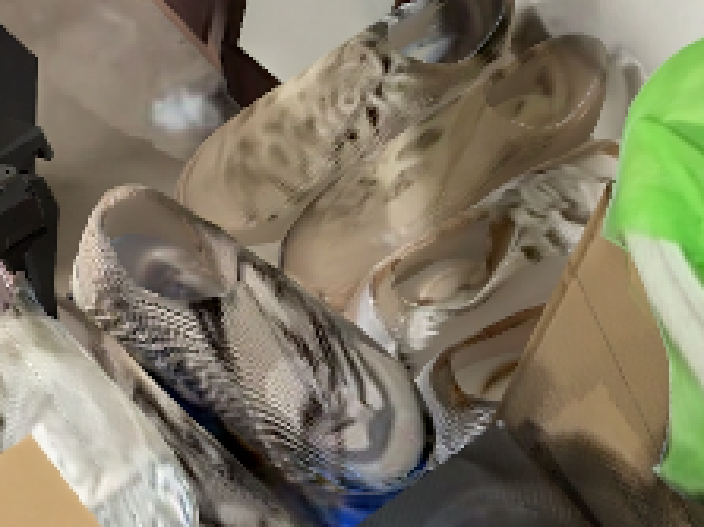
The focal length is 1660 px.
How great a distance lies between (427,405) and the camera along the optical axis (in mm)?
950

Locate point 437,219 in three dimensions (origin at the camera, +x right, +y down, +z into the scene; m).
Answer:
(0.049, -0.026, 1.001)

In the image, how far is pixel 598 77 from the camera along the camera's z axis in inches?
40.58

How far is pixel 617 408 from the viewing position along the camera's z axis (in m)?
0.694

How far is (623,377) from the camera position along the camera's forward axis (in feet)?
2.224

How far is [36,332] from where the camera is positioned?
2.478ft

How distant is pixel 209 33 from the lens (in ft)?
4.932

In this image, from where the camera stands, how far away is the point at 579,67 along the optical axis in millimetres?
1059

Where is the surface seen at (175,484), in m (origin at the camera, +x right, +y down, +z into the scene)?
(-0.081, 0.101, 0.758)

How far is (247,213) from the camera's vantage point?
100.8 cm

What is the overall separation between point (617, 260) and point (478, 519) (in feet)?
0.479

